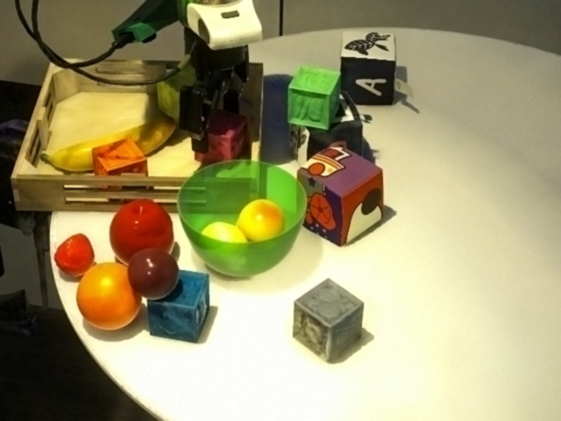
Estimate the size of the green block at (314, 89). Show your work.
True span ≈ 7.5 cm
Edge pixels: (308, 126), (318, 68)
Span in the image = √((318 - 308)² + (126 - 68)²) = 59 px
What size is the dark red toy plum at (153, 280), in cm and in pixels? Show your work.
True span ≈ 5.4 cm
Edge pixels: (153, 248), (153, 299)
Span in the image = 299 - 248 = 51 px
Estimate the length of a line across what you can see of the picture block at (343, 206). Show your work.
True span ≈ 11.9 cm
Edge pixels: (335, 145), (348, 242)
Span in the image = √((348 - 335)² + (242 - 145)²) = 98 px
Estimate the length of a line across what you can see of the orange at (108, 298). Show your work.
True span ≈ 7.2 cm
Edge pixels: (92, 266), (122, 327)
Span in the image = √((122 - 92)² + (327 - 266)²) = 68 px
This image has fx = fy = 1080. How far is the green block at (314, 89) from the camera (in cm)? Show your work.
Depth = focal length · true span / span in the image = 1080 · 7.5 / 59 = 137.3 cm
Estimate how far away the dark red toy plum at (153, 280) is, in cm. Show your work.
Depth = focal length · true span / span in the image = 1080 · 5.4 / 51 = 114.4 cm
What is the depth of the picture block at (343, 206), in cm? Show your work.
Depth = focal length · true span / span in the image = 1080 · 11.9 / 98 = 131.1 cm
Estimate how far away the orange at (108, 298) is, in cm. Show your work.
Depth = focal length · true span / span in the image = 1080 · 7.2 / 68 = 114.4 cm
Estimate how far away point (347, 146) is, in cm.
137.3
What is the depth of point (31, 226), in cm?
151.5
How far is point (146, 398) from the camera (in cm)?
110.2
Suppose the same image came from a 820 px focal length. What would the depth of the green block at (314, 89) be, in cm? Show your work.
Depth = focal length · true span / span in the image = 820 · 7.5 / 59 = 104.2 cm
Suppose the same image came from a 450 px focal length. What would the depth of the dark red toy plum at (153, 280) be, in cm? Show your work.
Depth = focal length · true span / span in the image = 450 · 5.4 / 51 = 47.6 cm
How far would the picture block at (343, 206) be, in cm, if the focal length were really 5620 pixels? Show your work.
Depth = focal length · true span / span in the image = 5620 · 11.9 / 98 = 682.4 cm
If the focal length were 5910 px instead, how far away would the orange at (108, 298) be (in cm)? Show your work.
Depth = focal length · true span / span in the image = 5910 · 7.2 / 68 = 625.8 cm
